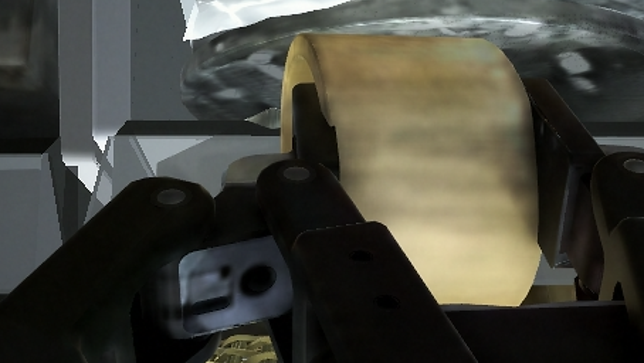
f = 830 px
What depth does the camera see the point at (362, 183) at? 143 mm
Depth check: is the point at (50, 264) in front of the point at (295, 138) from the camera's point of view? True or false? True
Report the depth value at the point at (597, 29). 304 mm
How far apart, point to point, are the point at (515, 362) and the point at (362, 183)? 58 mm
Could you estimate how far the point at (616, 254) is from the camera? 106 mm
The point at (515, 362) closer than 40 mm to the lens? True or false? False
